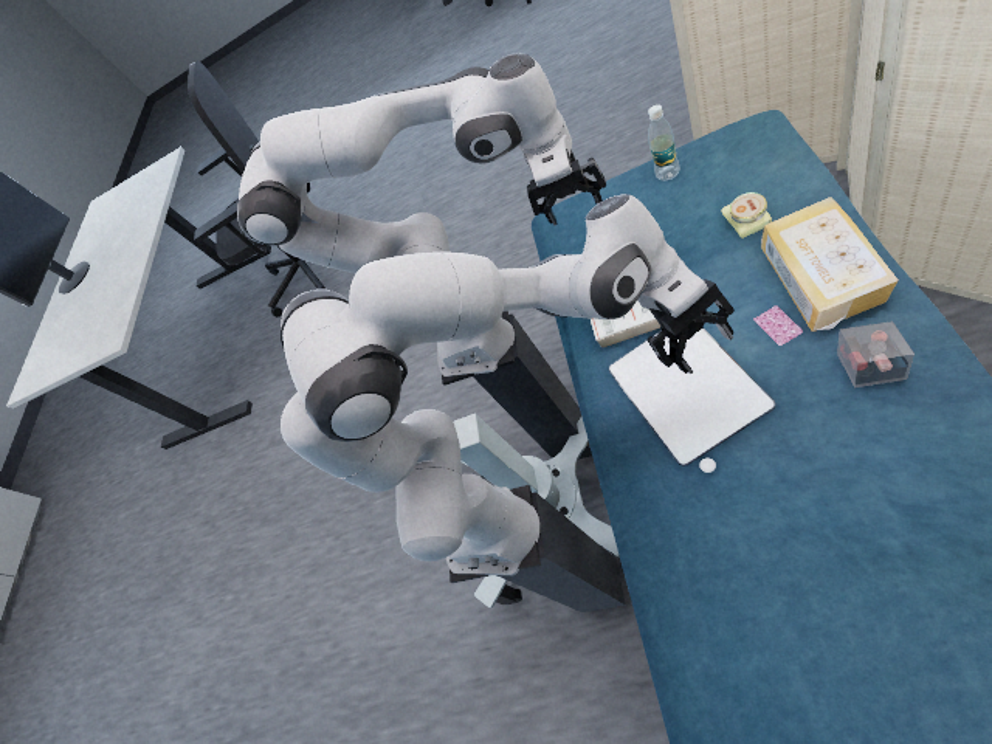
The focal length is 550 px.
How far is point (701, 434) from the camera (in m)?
1.109
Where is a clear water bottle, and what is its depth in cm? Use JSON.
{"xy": [657, 148], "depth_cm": 137.9}
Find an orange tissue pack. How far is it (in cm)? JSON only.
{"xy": [812, 276], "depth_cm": 109.5}
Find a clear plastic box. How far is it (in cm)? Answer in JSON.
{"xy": [871, 355], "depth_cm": 96.5}
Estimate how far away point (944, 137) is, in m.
1.302
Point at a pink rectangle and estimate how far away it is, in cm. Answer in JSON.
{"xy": [781, 334], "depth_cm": 114.1}
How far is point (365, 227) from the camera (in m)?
1.101
